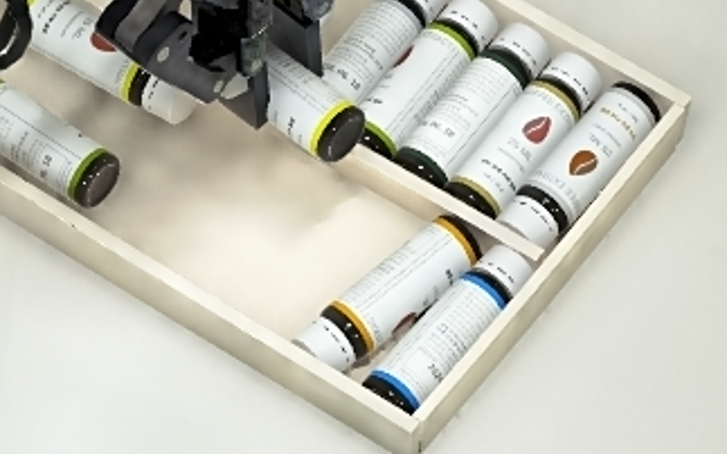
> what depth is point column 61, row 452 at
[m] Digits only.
1.73
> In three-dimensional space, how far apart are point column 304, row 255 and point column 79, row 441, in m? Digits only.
0.11
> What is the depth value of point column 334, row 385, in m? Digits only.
1.71
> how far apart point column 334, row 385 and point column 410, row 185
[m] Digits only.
0.09
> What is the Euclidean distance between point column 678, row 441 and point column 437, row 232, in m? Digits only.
0.12
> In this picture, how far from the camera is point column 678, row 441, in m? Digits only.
1.73
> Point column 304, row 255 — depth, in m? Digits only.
1.77
